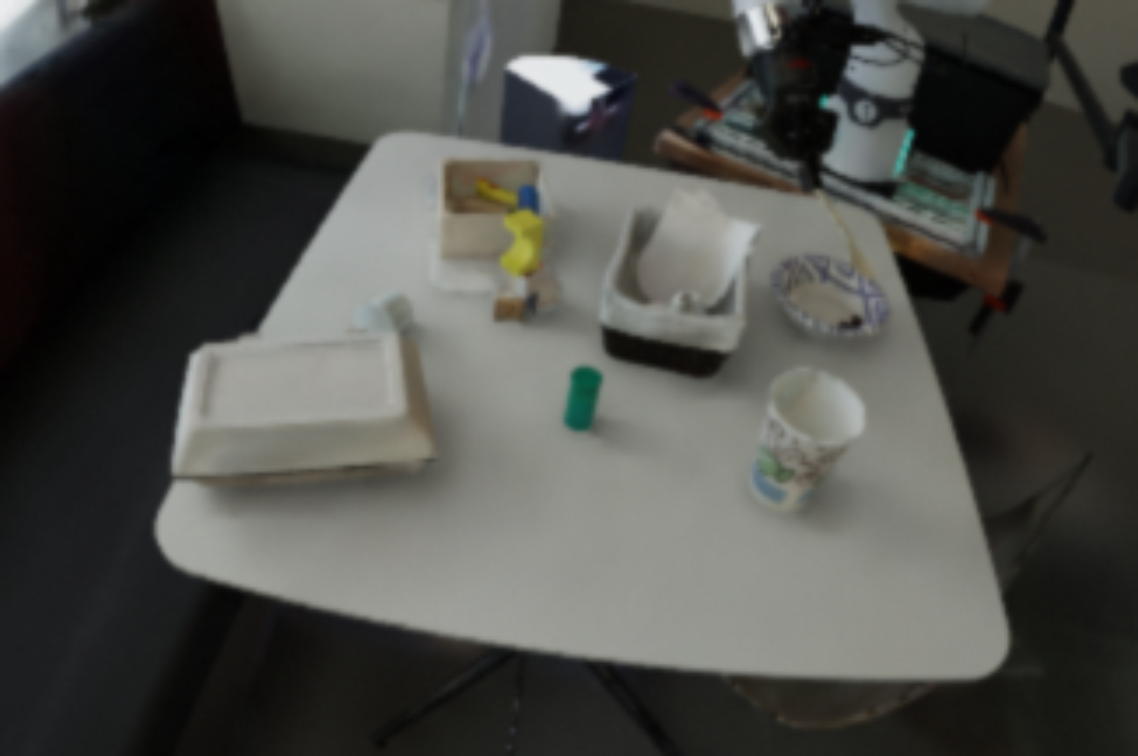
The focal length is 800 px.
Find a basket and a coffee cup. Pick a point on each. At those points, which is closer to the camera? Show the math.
Basket: at (628, 309), depth ≈ 77.4 cm
Coffee cup: at (803, 404), depth ≈ 70.1 cm
Depths: 70.1 < 77.4
Answer: coffee cup
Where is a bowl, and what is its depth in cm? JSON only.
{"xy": [838, 281], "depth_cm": 96.8}
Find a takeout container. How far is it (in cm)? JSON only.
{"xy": [344, 425], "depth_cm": 61.6}
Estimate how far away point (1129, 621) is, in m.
1.38
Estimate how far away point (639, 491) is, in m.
0.69
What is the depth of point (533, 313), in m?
0.87
